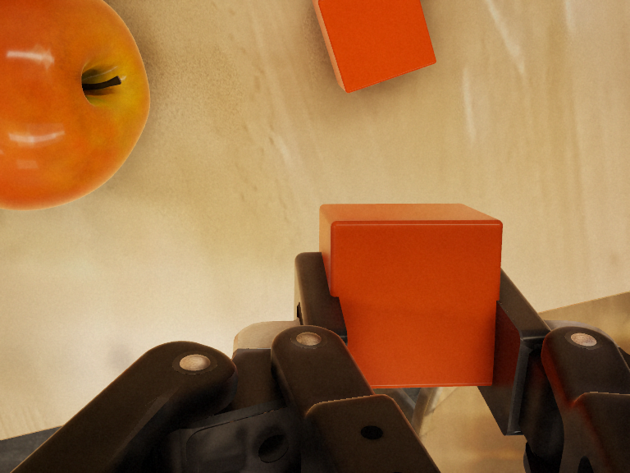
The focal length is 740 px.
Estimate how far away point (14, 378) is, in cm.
33.6
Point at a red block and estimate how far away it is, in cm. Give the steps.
Position in the image: (428, 333)
Edges: (410, 203), (410, 387)
Apparent size = 387 - 203 = 184 px
Real size ≈ 3.8 cm
Distance from the camera = focal length × real size / apparent size = 740 × 3.8 / 184 = 15.3 cm
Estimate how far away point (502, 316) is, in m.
0.138
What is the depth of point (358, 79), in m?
0.279
